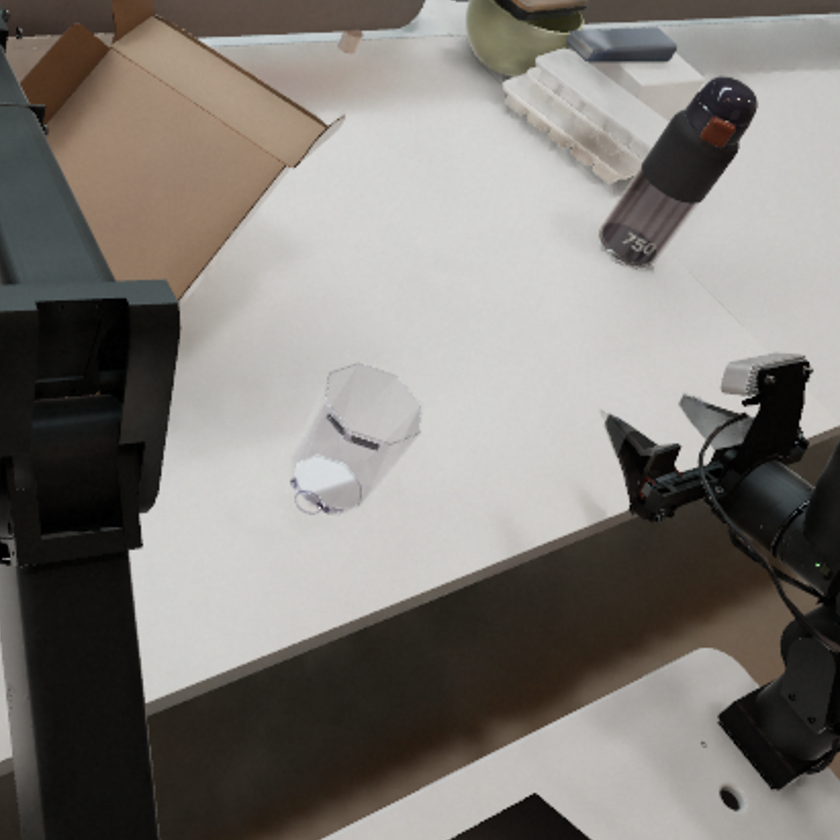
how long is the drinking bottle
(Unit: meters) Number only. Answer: 0.2
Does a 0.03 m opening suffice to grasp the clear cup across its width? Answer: no
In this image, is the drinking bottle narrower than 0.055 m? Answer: no
